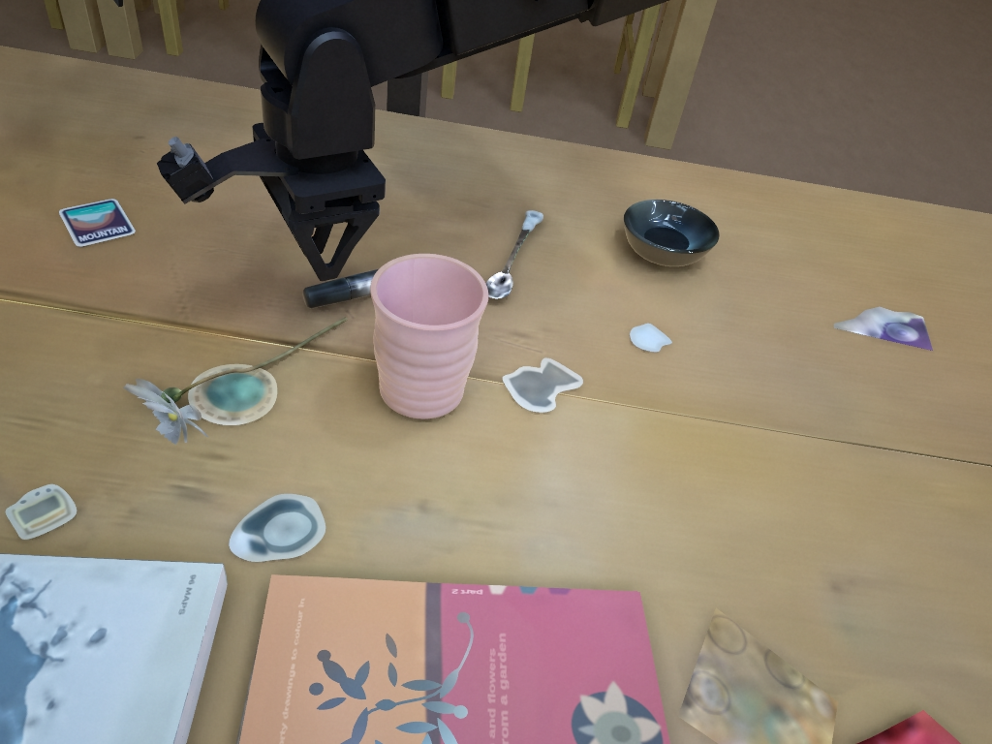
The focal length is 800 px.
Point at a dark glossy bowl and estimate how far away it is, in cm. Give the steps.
Position in the image: (657, 225)
Opposite edges: (625, 232), (719, 232)
Size in the image = 719 − 625 = 94 px
Actual size ≈ 9.2 cm
Distance = focal length × actual size / size in the image = 800 × 9.2 / 94 = 78.3 cm
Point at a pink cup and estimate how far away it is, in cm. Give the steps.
Position in the image: (418, 292)
Opposite edges: (429, 253), (429, 418)
Size in the image = 418 − 253 = 165 px
Actual size ≈ 12.0 cm
Distance = focal length × actual size / size in the image = 800 × 12.0 / 165 = 58.2 cm
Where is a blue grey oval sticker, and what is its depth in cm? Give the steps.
Position in the image: (295, 535)
Opposite edges: (233, 553), (320, 509)
Size in the image = √((320 − 233)² + (553 − 509)²) = 97 px
Actual size ≈ 6.0 cm
Distance = focal length × actual size / size in the image = 800 × 6.0 / 97 = 49.5 cm
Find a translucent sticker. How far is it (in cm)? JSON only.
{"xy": [740, 695], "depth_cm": 47.2}
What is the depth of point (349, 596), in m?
0.468
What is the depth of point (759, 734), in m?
0.456
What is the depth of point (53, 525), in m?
0.494
